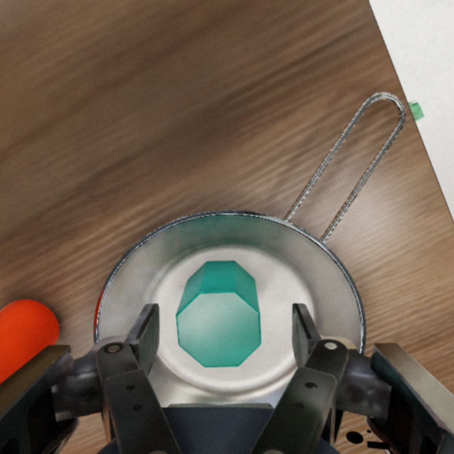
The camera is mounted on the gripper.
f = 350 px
Looking at this picture, how long is the green block in cm? Tell me briefly.
About 5.2 cm, I think.
Any idea how wide the green block is in cm? Tell me briefly.
I'd say 3.7 cm.
